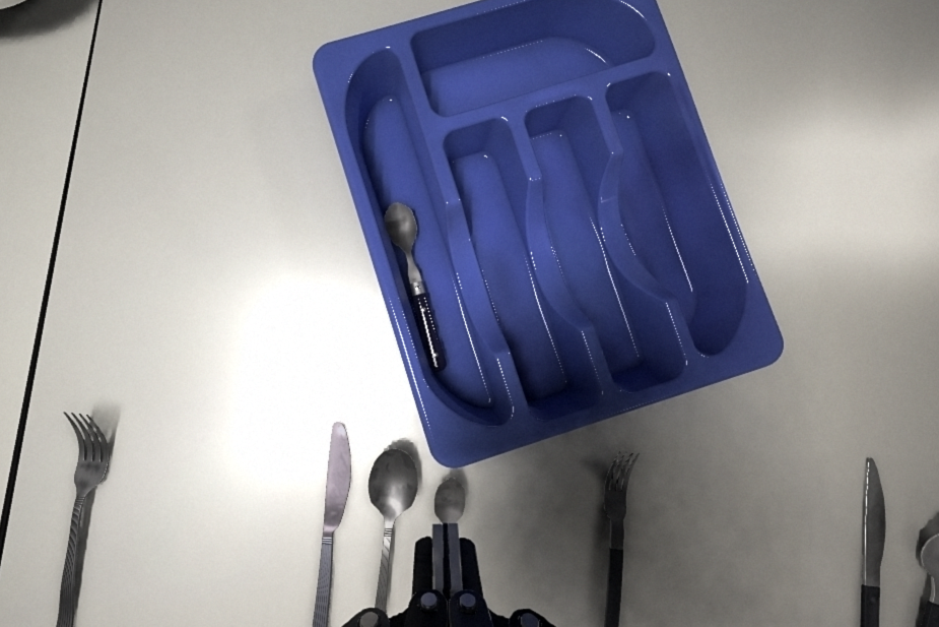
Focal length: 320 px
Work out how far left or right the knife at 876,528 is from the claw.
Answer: right: 38 cm
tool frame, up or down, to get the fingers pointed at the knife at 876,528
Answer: down
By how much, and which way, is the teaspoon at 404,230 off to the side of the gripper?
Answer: left: 3 cm
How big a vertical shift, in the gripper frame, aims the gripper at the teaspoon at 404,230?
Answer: up: 18 cm
